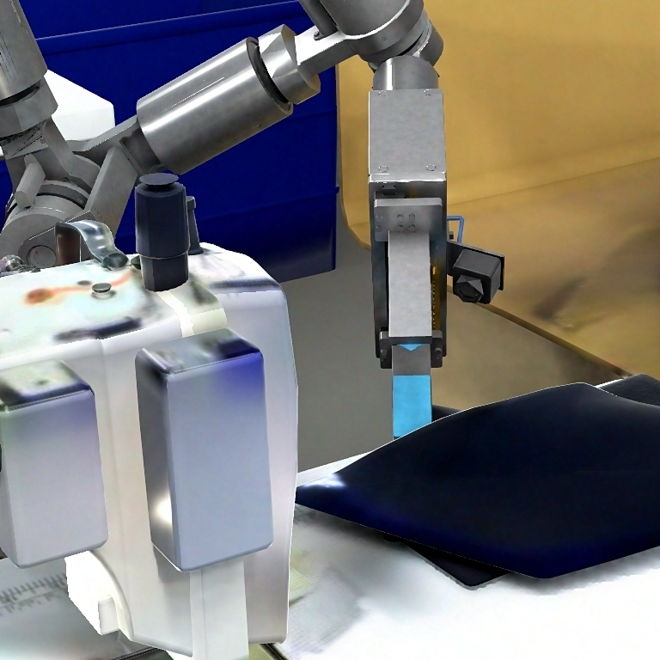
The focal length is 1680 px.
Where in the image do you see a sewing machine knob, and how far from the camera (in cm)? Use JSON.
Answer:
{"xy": [153, 195], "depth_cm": 59.3}

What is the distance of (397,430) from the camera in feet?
3.103

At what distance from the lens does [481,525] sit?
0.856 metres

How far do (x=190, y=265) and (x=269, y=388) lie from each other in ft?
0.180

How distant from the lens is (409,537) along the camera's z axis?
851 millimetres

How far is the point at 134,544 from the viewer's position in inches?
23.96

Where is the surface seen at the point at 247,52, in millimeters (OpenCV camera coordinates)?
(-55, -184, 1114)

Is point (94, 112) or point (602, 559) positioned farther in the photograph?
point (94, 112)

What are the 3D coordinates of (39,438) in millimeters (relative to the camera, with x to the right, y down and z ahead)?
(-95, 36, 547)

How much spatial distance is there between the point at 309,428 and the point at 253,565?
2016mm

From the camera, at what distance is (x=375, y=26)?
1086 millimetres

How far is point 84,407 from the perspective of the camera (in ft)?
1.811

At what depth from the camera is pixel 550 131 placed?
4.596 ft

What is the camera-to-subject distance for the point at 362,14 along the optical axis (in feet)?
3.541

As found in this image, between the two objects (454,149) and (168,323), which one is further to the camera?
(454,149)

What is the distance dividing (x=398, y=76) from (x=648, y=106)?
1.426 feet

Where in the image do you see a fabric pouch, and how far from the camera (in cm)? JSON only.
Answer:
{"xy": [495, 498], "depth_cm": 87.7}

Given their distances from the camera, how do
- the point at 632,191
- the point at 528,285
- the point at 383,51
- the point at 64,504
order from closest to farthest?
1. the point at 64,504
2. the point at 383,51
3. the point at 528,285
4. the point at 632,191

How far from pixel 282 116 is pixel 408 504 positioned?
355 mm
